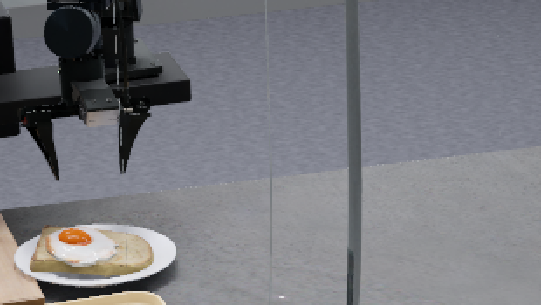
Q: What distance is the fried egg at (84, 253) from the camera at?
A: 3.17 metres
Q: Please report the distance between the lens and the spot at pixel (395, 232).
A: 3.29 metres
Q: What distance is there between the bread slice at (39, 260) and the fried egg at (84, 253)?
A: 0.06 metres
